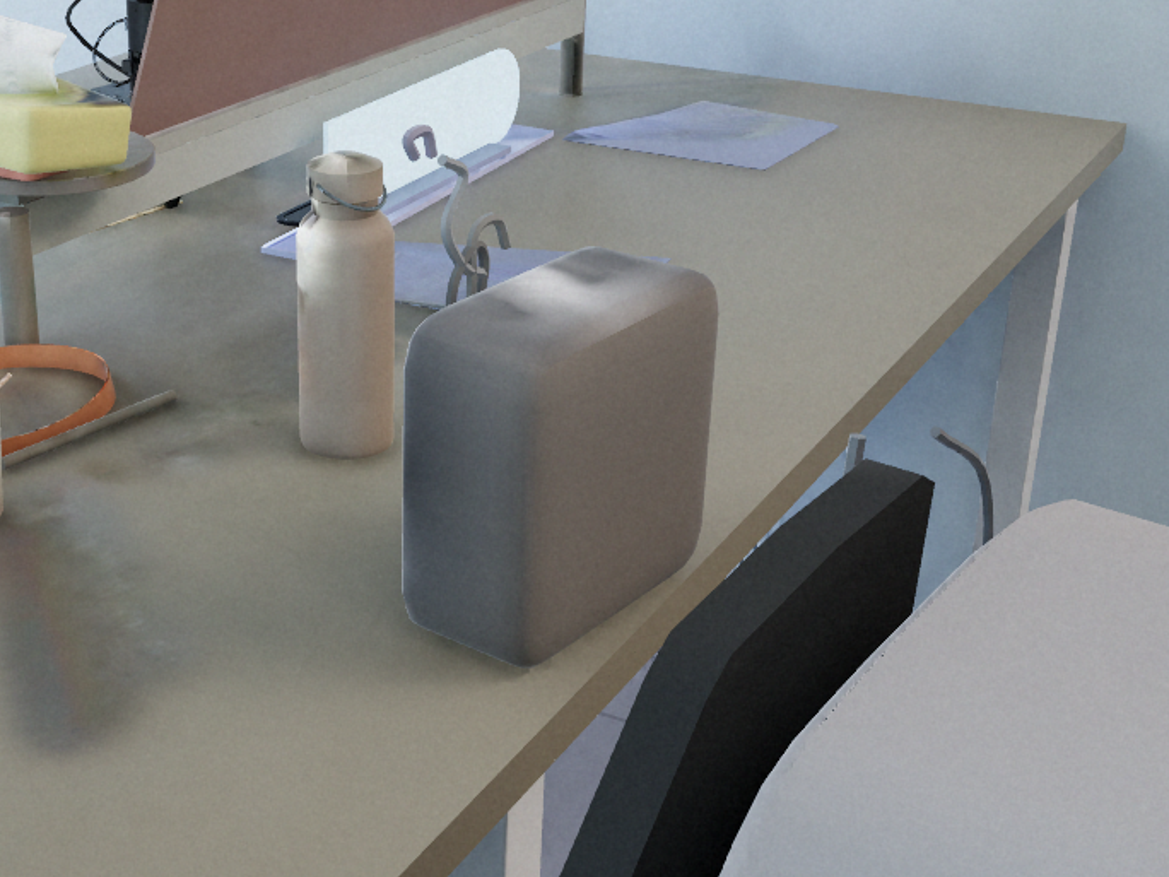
Prompt: open gripper how much for the flask (feet)?
Response: roughly 0.2 feet

Prompt: please estimate depth for the flask
(Unit: feet)
Response: Depth: 4.4 feet.

Prompt: Which has the lower depth value, the orange strap seen at (36,358) or the pale lavender paper seen at (682,139)?
Response: The nearer one is the orange strap.

